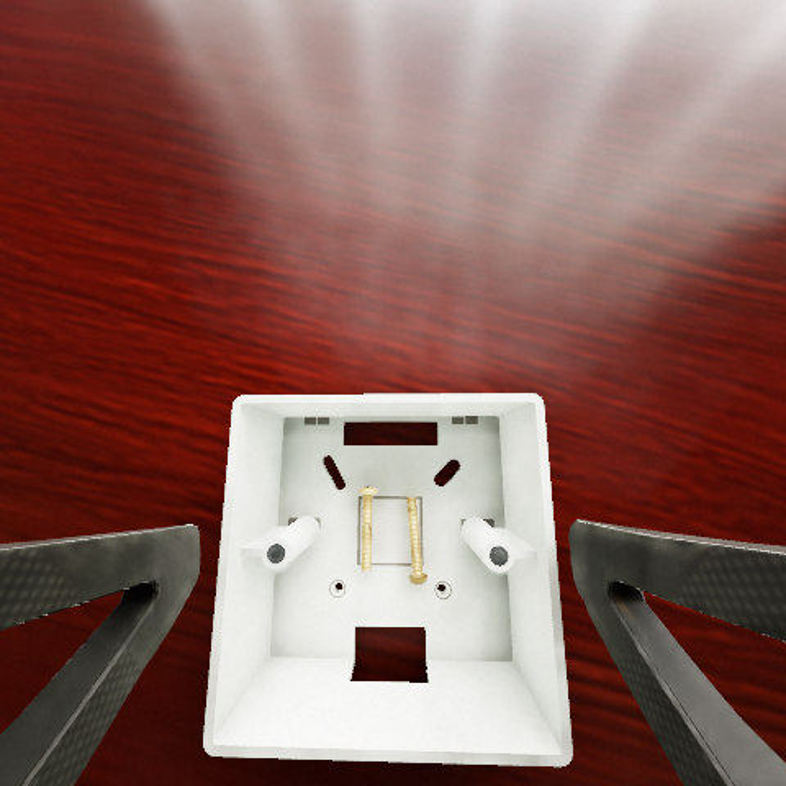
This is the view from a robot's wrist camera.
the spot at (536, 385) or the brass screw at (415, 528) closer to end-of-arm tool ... brass screw at (415, 528)
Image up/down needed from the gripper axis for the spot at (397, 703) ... down
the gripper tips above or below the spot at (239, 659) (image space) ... above
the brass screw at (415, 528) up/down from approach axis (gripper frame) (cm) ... down 1.0
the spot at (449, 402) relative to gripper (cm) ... right 1.8, then up 3.5, then forward 1.3
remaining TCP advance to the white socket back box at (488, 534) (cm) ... 1.3
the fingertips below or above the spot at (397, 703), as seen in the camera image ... above
